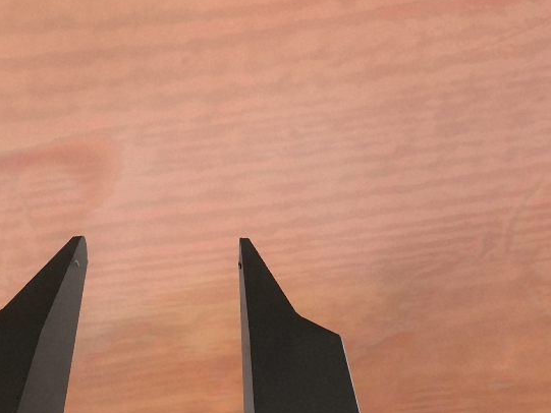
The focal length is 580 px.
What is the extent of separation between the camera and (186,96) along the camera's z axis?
0.133m

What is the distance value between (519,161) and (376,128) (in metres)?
0.038

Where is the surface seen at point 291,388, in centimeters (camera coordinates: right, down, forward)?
(0.2, 2.3, 7.3)

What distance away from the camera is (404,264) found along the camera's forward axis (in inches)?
6.48

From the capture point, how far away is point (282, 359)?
0.076 metres

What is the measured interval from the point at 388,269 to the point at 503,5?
7.1 cm

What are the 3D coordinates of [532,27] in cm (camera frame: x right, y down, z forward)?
(5.5, -3.9, 13.4)

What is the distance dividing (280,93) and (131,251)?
5.8 centimetres

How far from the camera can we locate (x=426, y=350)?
7.19 inches

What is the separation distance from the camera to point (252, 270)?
0.098m

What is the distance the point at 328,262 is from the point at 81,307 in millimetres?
71

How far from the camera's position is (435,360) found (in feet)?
0.607

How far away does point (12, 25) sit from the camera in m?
0.121

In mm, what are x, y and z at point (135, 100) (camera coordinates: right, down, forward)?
(-32, -25, 133)

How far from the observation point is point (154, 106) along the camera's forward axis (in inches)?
5.27

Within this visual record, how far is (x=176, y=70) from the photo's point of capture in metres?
0.130

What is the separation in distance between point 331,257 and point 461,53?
0.198 ft
